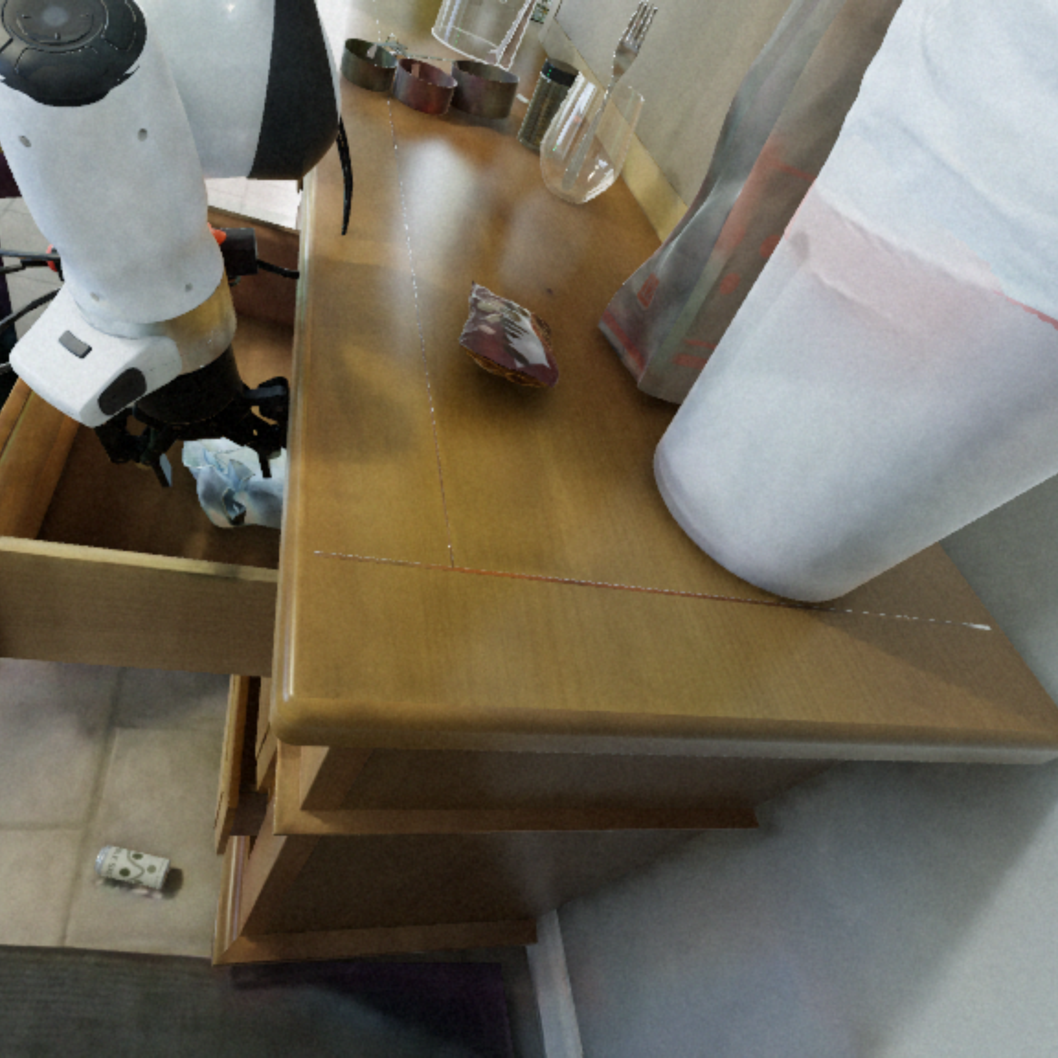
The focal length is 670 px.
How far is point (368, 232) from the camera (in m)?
0.553
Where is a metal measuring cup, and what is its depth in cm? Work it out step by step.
Position in the image: (427, 89)
Opposite edges: (342, 53), (512, 105)
Span in pixels = sqrt((512 - 342)^2 + (105 - 53)^2) = 178 px
True span: about 20.5 cm
Distance from the camera = focal length * true span / span in pixels = 670 * 20.5 / 178 = 77.2 cm
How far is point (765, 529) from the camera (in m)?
0.384
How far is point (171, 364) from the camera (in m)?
0.399
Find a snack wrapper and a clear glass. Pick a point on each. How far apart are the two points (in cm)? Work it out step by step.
Snack wrapper: pixel (517, 340), depth: about 44.0 cm
Clear glass: pixel (596, 142), depth: about 67.5 cm
Offset across the image: about 28.6 cm
Depth offset = 67.5 - 44.0 = 23.5 cm
Straight-line distance = sqrt(offset across the image^2 + depth offset^2) = sqrt(28.6^2 + 23.5^2) = 37.0 cm
